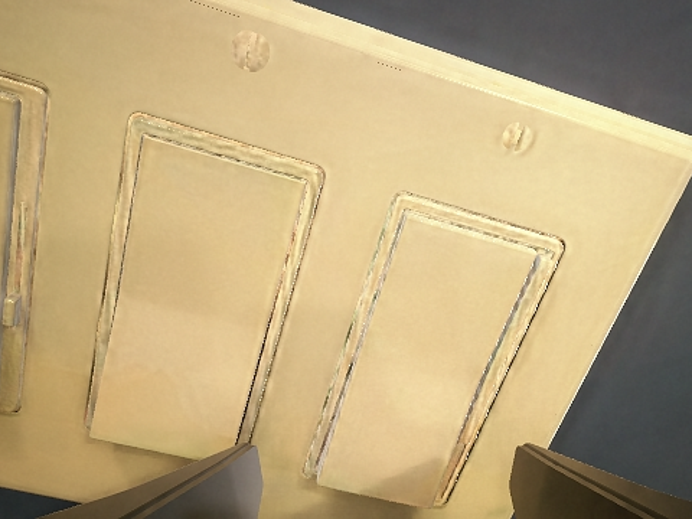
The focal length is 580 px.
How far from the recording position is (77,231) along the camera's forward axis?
105 millimetres

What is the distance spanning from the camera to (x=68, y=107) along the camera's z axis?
0.10 meters

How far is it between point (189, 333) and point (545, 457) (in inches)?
2.62

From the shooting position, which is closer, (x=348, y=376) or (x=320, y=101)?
(x=320, y=101)

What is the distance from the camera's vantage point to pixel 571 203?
101mm

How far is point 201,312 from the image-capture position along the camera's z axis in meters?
0.11

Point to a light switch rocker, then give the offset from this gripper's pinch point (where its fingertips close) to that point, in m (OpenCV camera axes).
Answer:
(237, 211), offset (-0.026, -0.045, 0.000)

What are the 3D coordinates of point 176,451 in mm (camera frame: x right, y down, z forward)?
(-34, 38, 117)

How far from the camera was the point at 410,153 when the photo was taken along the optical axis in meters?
0.10

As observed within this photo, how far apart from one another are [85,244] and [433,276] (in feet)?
0.21

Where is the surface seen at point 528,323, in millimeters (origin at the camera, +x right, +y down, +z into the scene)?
(35, 12, 110)

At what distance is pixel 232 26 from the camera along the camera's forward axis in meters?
0.09

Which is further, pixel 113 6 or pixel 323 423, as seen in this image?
pixel 323 423

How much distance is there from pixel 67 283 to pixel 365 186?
58 millimetres

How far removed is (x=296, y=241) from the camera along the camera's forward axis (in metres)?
0.10

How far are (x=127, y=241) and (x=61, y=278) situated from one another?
0.02 meters

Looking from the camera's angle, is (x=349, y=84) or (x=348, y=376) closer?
(x=349, y=84)

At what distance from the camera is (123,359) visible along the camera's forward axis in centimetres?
11.1
